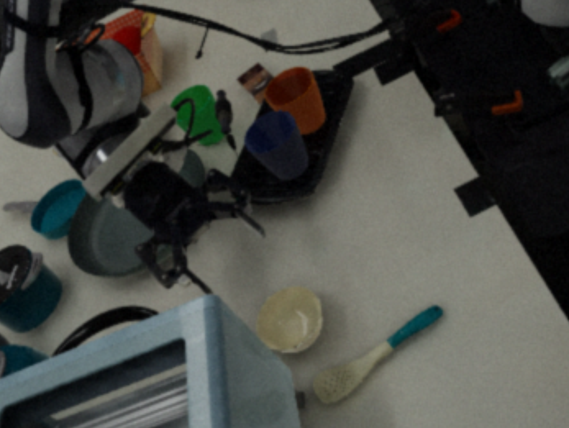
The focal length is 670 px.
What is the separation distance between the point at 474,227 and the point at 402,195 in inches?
4.27

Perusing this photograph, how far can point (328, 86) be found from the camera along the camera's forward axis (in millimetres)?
1037

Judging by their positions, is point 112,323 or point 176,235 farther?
point 176,235

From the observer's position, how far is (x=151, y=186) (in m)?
0.796

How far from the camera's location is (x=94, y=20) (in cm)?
78.8

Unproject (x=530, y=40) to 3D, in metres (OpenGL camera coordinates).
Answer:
(0.332, 0.235, -0.907)

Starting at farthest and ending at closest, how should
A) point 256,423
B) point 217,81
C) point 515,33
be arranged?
point 217,81
point 515,33
point 256,423

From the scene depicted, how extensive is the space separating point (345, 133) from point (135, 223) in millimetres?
357

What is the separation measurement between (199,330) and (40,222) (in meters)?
0.668

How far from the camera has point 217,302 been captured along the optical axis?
2.073 feet

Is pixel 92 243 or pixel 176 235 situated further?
pixel 92 243

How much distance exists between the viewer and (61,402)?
66.5 centimetres

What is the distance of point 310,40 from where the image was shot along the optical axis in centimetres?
115.8

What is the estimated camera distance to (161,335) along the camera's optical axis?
2.061 ft

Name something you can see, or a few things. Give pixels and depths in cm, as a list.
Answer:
- teal pot [15,317]: 98.6 cm
- slotted spoon [379,351]: 74.0 cm
- small cream bowl [281,317]: 82.3 cm

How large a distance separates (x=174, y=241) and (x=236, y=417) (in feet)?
0.896

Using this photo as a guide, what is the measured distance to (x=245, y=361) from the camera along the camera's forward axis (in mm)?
636

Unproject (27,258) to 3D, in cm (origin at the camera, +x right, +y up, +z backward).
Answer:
(-38.1, -6.5, -99.2)
